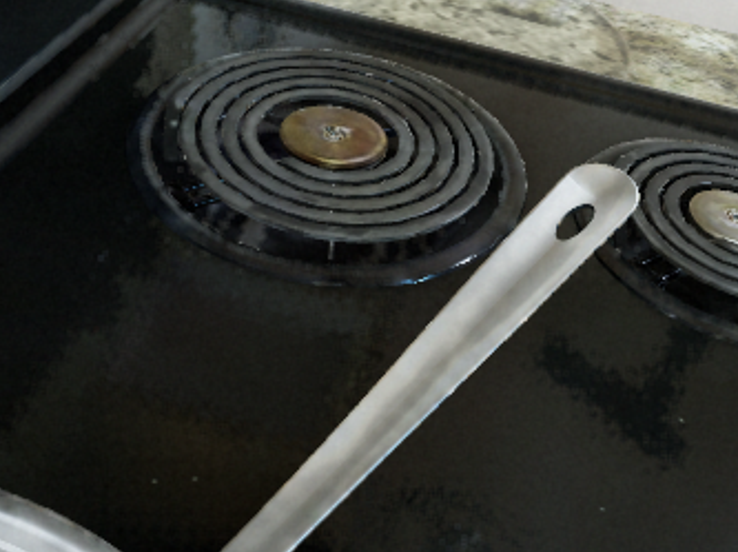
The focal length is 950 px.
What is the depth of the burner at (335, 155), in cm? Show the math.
Actual size ≈ 18.8 cm
Opposite edges: (172, 94), (471, 206)
Size in pixels = √((471 − 172)² + (206 − 94)²) = 319 px
Depth = focal length × actual size / size in pixels = 950 × 18.8 / 319 = 56.0 cm
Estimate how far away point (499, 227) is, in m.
0.522
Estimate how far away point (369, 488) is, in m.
0.379
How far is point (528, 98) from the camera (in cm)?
64.5
